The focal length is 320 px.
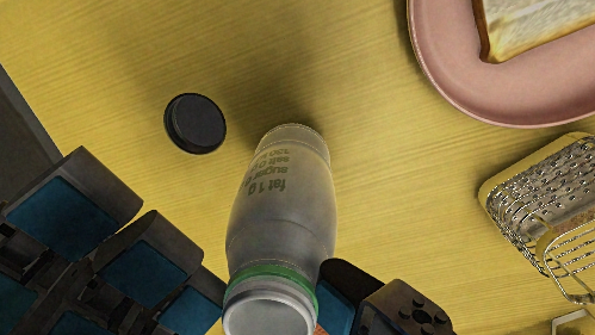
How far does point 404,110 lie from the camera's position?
0.30m

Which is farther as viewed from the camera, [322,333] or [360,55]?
[322,333]

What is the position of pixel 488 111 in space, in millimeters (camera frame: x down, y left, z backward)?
(-44, -157, -285)

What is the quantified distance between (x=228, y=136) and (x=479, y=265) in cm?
30.6

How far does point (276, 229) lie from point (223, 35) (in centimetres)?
20.2

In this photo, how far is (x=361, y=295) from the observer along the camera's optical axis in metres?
0.12

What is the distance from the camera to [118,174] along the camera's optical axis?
1.076 feet

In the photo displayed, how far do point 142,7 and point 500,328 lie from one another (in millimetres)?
516

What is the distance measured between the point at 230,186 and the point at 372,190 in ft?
0.48

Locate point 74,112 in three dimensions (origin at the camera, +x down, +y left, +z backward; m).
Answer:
(-0.052, 0.217, -0.305)

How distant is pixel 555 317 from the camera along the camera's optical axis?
0.38m

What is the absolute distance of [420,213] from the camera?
33.7cm

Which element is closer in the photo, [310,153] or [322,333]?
[310,153]

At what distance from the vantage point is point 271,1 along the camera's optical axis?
27.1 centimetres

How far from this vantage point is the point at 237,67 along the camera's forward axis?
28.8 cm

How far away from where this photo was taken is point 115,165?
324 mm

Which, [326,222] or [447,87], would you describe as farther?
[447,87]
